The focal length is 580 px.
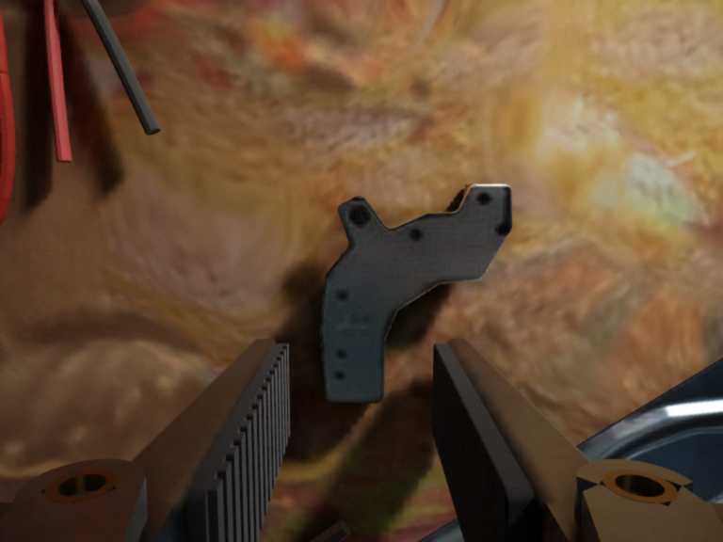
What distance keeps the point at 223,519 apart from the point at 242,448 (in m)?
0.011

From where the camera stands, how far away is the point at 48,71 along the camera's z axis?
0.117m

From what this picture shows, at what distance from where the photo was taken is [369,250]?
0.117 m

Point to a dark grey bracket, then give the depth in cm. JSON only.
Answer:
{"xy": [348, 355], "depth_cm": 12.0}

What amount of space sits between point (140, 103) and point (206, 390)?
0.060m

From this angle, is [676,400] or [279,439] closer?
[279,439]

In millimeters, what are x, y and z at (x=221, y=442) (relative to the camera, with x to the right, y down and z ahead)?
(-18, 22, 73)

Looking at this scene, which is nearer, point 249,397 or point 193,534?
point 193,534

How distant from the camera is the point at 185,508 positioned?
6.1cm

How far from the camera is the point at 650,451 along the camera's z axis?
130 millimetres

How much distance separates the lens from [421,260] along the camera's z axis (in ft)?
0.385

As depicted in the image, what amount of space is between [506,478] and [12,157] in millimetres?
109

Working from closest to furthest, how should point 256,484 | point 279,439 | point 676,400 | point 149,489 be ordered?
point 149,489 → point 256,484 → point 279,439 → point 676,400

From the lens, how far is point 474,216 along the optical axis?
0.116 m

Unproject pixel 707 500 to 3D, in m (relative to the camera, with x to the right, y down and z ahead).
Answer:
(0.078, 0.052, 0.131)

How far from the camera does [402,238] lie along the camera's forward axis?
11.7 cm

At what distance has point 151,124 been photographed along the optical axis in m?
0.115
